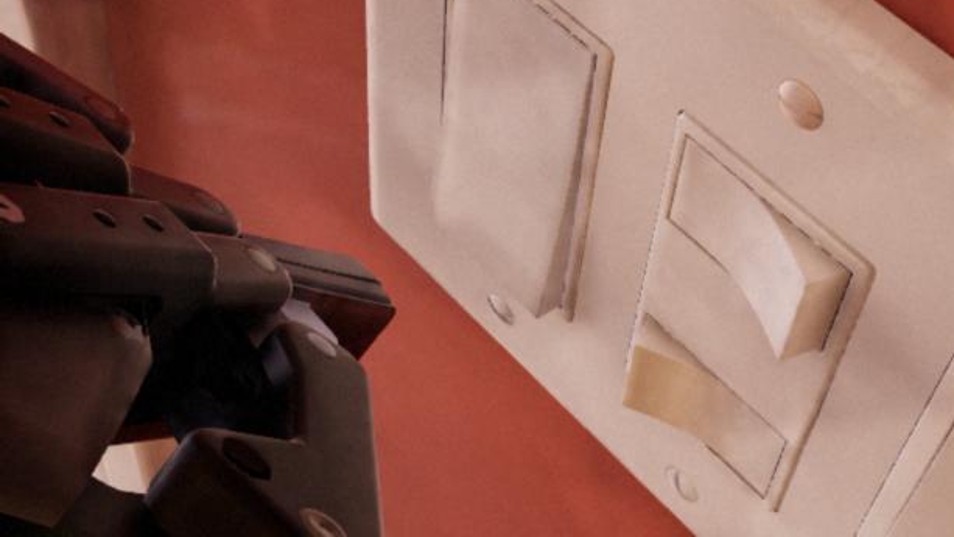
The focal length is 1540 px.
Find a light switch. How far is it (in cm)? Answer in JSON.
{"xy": [789, 298], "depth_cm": 19.4}
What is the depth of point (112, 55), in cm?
39.2
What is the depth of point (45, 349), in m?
0.146
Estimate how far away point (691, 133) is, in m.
0.200
